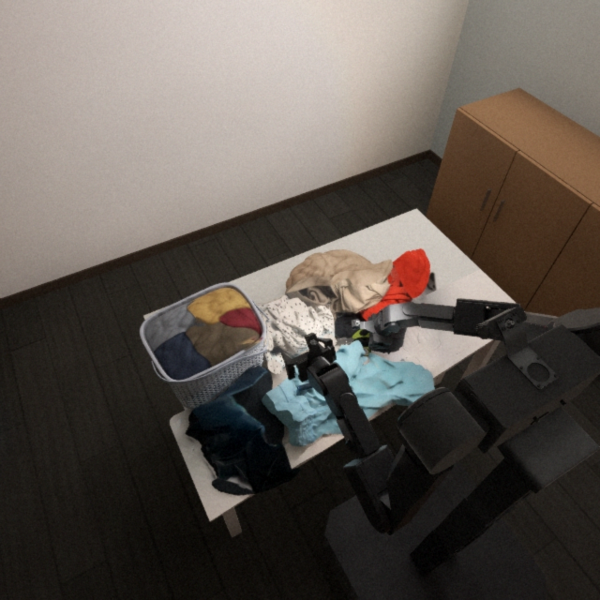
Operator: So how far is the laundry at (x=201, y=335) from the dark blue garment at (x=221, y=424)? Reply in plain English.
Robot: It's about 0.28 m.
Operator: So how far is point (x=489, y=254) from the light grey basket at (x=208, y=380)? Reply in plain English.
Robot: It's about 1.94 m.
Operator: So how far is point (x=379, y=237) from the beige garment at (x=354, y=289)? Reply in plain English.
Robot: It's about 0.47 m.
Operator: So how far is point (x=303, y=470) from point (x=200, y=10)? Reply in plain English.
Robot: It's about 2.06 m.
